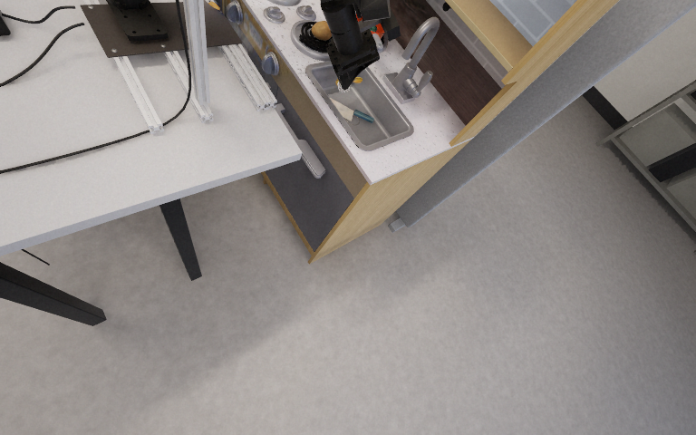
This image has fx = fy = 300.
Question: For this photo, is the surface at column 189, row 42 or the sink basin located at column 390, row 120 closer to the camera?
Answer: the surface at column 189, row 42

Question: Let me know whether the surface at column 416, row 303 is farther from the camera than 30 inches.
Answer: yes

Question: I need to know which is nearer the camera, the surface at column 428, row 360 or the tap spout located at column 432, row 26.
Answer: the tap spout located at column 432, row 26

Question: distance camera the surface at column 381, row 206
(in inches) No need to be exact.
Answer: ~37 inches

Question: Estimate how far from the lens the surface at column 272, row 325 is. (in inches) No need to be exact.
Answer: ~40 inches

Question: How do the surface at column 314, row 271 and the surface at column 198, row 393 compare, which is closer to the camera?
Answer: the surface at column 198, row 393

